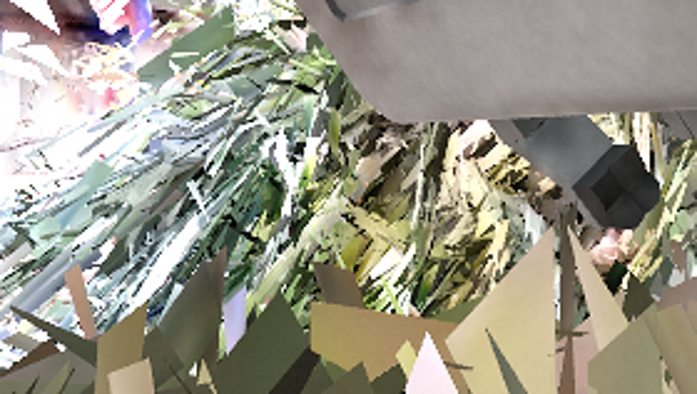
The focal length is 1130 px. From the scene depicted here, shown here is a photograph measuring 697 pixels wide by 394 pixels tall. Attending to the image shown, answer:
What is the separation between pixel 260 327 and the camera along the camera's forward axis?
31.1 cm

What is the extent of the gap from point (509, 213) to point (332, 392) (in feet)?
2.877

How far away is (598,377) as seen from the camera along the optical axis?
0.210 m

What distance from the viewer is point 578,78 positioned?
23.6 cm

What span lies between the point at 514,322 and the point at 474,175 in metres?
0.853

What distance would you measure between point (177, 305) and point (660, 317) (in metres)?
0.162

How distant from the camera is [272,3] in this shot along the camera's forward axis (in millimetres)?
1236

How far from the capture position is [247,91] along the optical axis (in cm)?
116.4

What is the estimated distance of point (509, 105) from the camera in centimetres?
27.4

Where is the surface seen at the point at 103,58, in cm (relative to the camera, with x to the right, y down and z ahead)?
(-29.9, -17.0, 139.0)

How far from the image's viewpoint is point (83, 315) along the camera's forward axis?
0.349 meters

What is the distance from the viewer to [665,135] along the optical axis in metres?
1.027

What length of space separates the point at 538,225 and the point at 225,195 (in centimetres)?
31.9

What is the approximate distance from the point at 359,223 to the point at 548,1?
75.4 cm

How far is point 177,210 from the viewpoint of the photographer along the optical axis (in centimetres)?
122.7

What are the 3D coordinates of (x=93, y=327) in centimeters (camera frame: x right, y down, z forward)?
(-7.7, 3.9, 34.8)

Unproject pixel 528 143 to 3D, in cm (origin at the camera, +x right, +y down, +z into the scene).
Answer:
(4.9, -1.5, 30.5)
